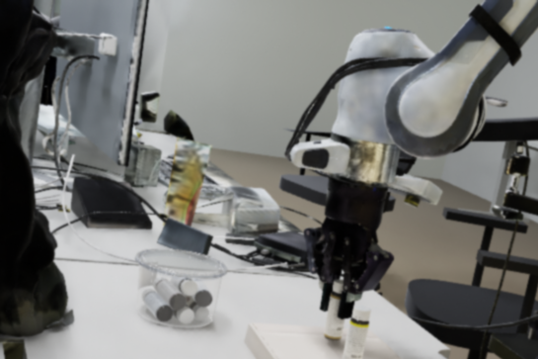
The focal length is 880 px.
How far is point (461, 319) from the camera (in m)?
2.375
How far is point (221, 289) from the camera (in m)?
1.384
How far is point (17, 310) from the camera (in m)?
1.019
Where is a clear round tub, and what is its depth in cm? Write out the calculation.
Pixel: (172, 291)
Edges: (137, 292), (215, 304)
Size in pixels = sqrt((215 - 137)^2 + (304 - 292)^2) = 79 px
Real size: about 10.5 cm
Distance from the camera = focal length * real size / size in pixels = 880 * 10.5 / 79 = 117.0 cm
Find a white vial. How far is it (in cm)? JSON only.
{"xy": [332, 332], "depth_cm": 113.9}
